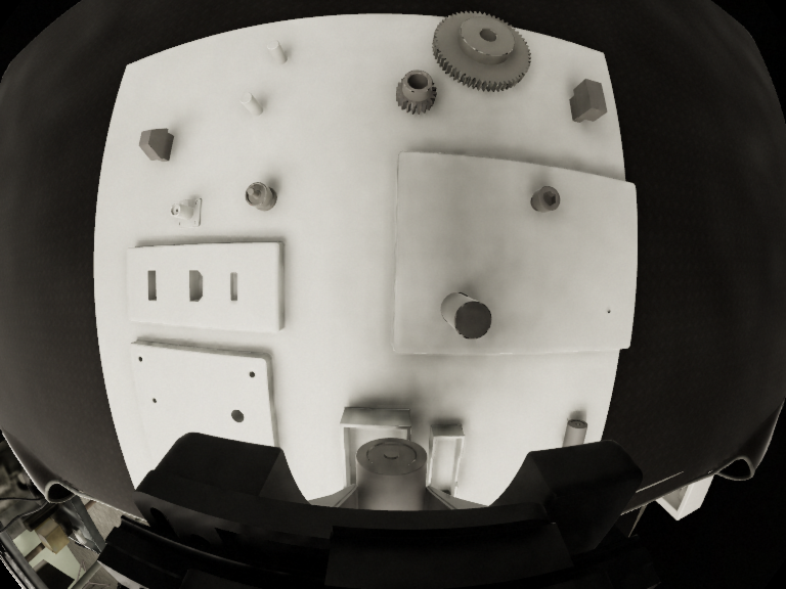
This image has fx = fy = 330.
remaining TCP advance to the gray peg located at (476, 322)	0.016 meters.
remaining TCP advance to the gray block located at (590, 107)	0.064 meters.
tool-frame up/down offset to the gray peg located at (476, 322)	Up by 0.083 meters.
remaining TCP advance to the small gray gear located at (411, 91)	0.067 meters.
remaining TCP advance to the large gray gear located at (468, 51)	0.079 meters.
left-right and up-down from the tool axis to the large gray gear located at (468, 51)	Right by 0.045 meters; up by 0.224 meters.
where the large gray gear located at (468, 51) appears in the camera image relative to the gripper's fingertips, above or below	Above.
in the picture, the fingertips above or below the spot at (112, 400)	Below.
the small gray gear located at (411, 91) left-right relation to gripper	Right.
